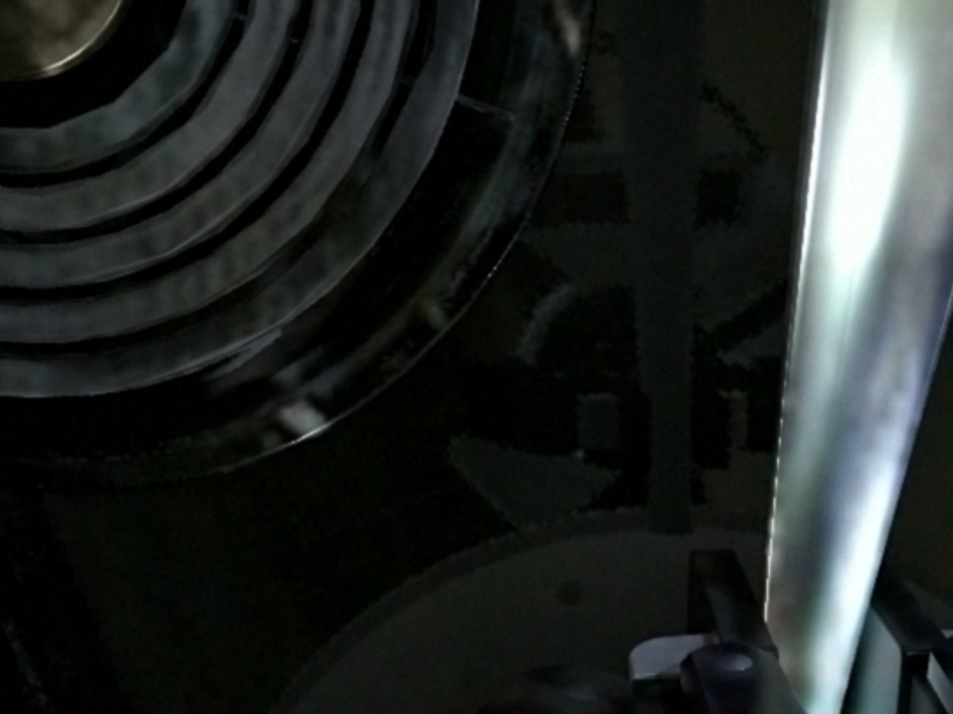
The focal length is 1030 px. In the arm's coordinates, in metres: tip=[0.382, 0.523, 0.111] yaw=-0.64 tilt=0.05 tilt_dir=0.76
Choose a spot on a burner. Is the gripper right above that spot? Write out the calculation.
Burner: pixel (285, 123)
Going straight down, the gripper lands at: (718, 495)
Gap right in the picture ≈ -0.088 m
Gap up in the picture ≈ 0.080 m
Picture right, in the arm's axes = (cos(yaw), sin(yaw)) = (cos(-0.64), sin(-0.64)) = (0.802, -0.597)
Picture up, in the arm's axes = (-sin(yaw), cos(yaw)) = (0.597, 0.802)
Move = gap right × picture right + gap up × picture up = -0.088 × (0.802, -0.597) + 0.080 × (0.597, 0.802) = (-0.023, 0.117) m
Target = tip + move = (0.382, 0.523) + (-0.023, 0.117) = (0.359, 0.640) m
Length of the move = √((-0.023)² + 0.117²) = 0.119 m
Lined up (within 0.02 m)? 0.119 ≥ 0.02, so no
